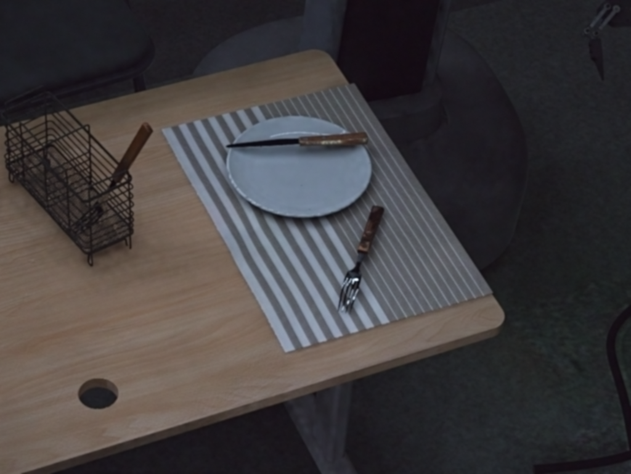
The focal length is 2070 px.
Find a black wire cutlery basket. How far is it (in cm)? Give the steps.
Position in the image: (46, 165)
Edge pixels: (4, 105), (131, 239)
Apparent size = sqrt((131 - 4)^2 + (239 - 105)^2) = 185 px
True size: about 24.9 cm
Distance from the camera = focal length * true size / apparent size = 2070 * 24.9 / 185 = 278.6 cm
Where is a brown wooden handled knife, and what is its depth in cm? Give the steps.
Position in the image: (346, 138)
Edge pixels: (252, 141), (367, 138)
Apparent size = sqrt((367 - 252)^2 + (141 - 138)^2) = 115 px
True size: about 16.4 cm
Distance from the camera = focal length * true size / apparent size = 2070 * 16.4 / 115 = 295.2 cm
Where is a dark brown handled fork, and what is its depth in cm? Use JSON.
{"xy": [374, 213], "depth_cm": 284.5}
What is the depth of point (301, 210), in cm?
284.4
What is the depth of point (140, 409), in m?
2.596
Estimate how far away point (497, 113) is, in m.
3.539
